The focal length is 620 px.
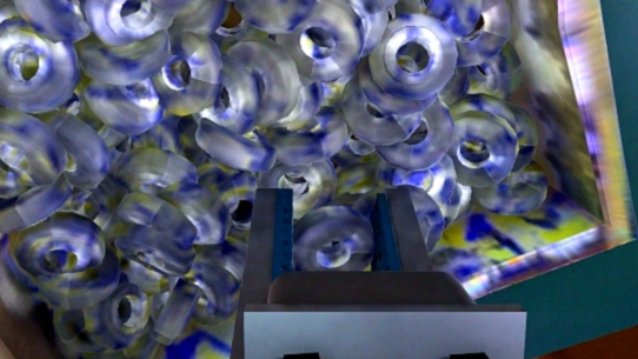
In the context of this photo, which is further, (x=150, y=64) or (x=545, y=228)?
(x=545, y=228)

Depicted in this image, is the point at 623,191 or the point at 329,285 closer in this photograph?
the point at 329,285

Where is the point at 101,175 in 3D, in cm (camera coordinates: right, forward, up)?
(-5.5, 15.4, 0.1)

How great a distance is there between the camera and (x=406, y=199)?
0.150 meters

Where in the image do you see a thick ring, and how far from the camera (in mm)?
[1, 74], 139 mm

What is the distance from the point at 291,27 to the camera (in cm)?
14.6

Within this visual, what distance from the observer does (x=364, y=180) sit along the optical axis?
0.180 meters

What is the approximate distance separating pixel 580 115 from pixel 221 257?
0.322 ft

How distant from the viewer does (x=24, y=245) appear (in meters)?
0.155

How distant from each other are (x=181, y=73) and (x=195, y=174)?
0.028m

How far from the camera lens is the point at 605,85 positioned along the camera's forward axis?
0.148 meters

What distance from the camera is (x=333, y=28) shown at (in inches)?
5.86

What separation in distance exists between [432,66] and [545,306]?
0.402 ft

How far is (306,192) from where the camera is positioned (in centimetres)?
17.8

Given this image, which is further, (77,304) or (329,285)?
(77,304)

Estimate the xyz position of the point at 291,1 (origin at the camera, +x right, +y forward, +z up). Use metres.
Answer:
(-0.006, 0.142, 0.041)

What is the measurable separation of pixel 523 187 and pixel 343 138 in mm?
55

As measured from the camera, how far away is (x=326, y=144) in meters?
0.160
